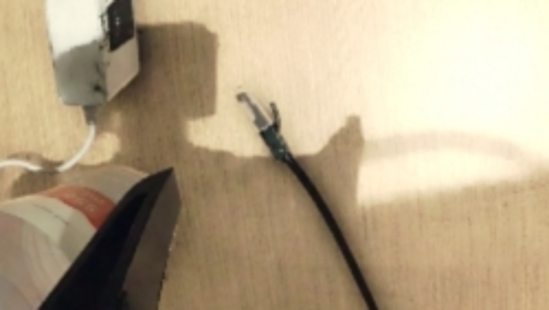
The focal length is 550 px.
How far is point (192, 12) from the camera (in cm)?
27.2
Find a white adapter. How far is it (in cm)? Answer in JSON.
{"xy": [88, 40], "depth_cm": 22.5}
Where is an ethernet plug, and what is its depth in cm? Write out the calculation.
Location: (279, 146)
Edge pixels: (248, 88), (289, 159)
Apparent size = sqrt((289 - 248)^2 + (159 - 88)^2) = 82 px
True size: about 4.1 cm
Depth = focal length * true size / apparent size = 550 * 4.1 / 82 = 27.5 cm
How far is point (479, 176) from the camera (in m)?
0.28
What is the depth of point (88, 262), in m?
0.09
